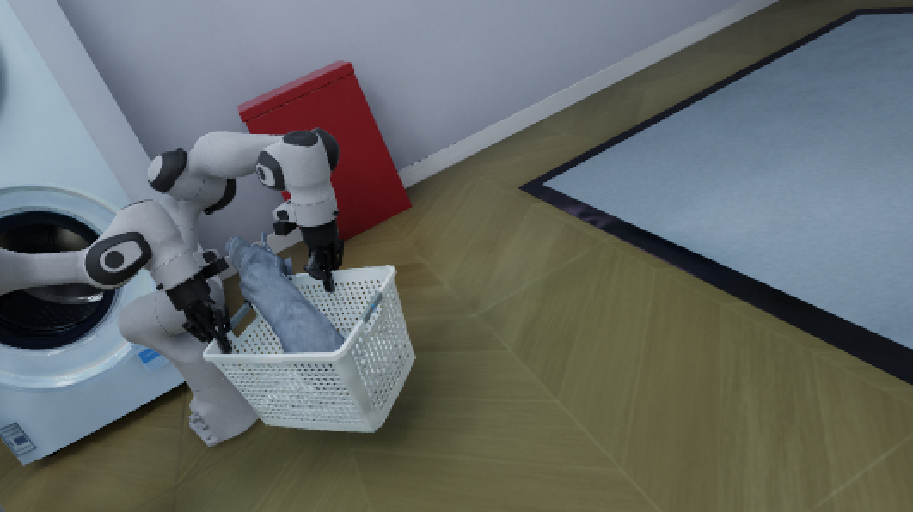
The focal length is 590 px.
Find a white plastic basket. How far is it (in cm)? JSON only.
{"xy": [344, 359], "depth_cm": 100.3}
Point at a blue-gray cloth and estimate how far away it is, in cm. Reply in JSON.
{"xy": [274, 298], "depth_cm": 117.2}
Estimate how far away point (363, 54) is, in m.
2.336
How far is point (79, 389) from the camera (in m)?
1.582
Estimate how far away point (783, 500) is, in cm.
81.7
